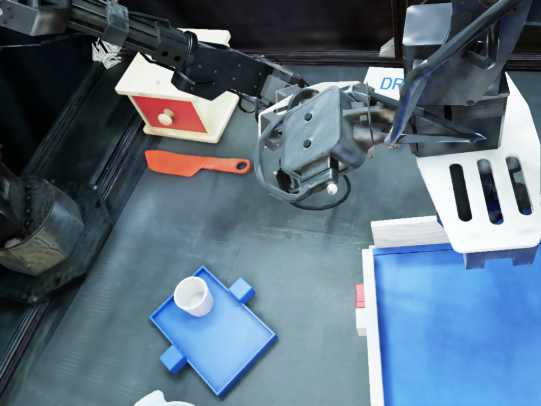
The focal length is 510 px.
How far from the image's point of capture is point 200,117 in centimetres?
81.9

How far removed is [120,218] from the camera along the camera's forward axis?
81.5cm

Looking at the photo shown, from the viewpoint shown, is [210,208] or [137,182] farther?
[137,182]

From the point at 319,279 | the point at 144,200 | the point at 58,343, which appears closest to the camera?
the point at 319,279

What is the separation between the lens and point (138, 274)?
75.1cm

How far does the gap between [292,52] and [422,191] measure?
359mm

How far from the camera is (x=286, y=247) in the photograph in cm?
71.5

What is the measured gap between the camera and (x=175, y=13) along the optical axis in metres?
0.924

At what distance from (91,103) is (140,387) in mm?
578

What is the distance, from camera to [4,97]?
0.859 metres

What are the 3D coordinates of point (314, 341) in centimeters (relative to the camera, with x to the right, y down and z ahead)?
(5.4, 17.0, 63.3)

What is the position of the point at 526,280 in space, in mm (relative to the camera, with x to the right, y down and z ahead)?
(187, 56, 375)

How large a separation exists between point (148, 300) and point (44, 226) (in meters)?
0.176

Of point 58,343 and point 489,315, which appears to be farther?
point 58,343

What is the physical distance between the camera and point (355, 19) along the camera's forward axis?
2.691 feet

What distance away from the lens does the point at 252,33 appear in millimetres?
909

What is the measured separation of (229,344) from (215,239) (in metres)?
0.162
